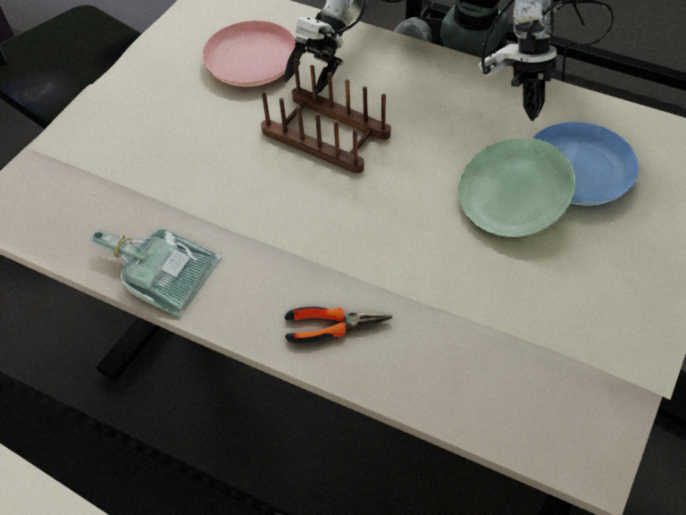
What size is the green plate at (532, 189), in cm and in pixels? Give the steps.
Actual size ~ 19.1 cm
Edges: (458, 187), (575, 187)
Size in pixels = 575 - 458 = 117 px
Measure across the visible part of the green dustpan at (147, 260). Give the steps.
Actual size ~ 20.4 cm
Edges: (92, 233), (201, 287)
Size in pixels = sqrt((201 - 92)**2 + (287 - 233)**2) = 122 px
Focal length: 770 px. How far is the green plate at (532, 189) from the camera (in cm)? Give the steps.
Depth = focal length * actual size / size in pixels = 770 * 19.1 / 117 = 125.7 cm
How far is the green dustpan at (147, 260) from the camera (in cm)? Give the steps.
Depth = focal length * actual size / size in pixels = 770 * 20.4 / 122 = 128.8 cm
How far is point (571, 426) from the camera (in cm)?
107.9
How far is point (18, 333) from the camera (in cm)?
212.1
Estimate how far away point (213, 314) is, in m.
1.21
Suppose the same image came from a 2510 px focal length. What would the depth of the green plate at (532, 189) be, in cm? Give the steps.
Depth = focal length * actual size / size in pixels = 2510 * 19.1 / 117 = 409.8 cm
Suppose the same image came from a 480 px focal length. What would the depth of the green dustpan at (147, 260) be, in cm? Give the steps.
Depth = focal length * actual size / size in pixels = 480 * 20.4 / 122 = 80.3 cm
